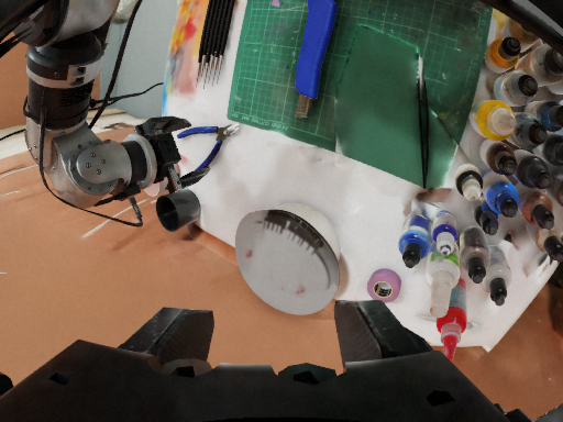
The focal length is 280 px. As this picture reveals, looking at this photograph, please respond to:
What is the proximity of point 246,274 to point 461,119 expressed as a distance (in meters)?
0.344

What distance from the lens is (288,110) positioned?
0.339 metres

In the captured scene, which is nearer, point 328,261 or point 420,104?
point 420,104

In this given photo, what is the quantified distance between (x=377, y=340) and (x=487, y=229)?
22.3cm

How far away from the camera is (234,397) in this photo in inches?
0.60

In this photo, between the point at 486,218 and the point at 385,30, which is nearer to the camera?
the point at 486,218

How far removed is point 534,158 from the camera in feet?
0.559

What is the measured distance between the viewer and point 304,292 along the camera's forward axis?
358 mm

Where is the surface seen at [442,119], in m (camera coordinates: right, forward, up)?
(0.167, 0.249, 0.095)

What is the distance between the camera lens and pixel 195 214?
47.9 cm

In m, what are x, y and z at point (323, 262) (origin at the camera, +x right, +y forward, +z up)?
(0.050, 0.329, -0.061)

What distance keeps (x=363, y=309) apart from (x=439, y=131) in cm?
26.3

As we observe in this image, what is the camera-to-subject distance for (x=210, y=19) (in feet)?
1.118

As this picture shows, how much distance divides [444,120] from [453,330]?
0.697 feet

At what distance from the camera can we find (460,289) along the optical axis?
0.891ft

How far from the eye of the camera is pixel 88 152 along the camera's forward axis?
8.38 inches

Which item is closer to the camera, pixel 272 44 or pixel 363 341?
pixel 363 341
